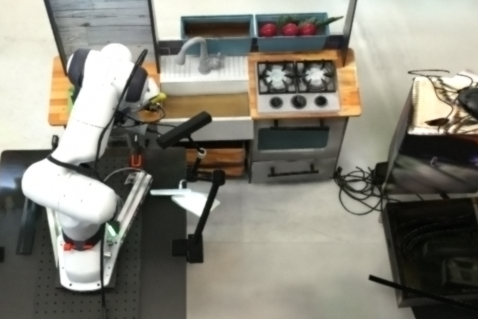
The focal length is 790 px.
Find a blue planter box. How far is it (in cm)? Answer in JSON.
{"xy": [237, 30], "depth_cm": 287.0}
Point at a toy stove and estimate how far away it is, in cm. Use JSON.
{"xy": [271, 87], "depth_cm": 284.9}
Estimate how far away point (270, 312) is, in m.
3.014
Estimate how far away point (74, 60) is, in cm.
206.7
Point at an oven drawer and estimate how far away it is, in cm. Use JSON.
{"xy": [292, 171], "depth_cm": 319.0}
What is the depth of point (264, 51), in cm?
288.6
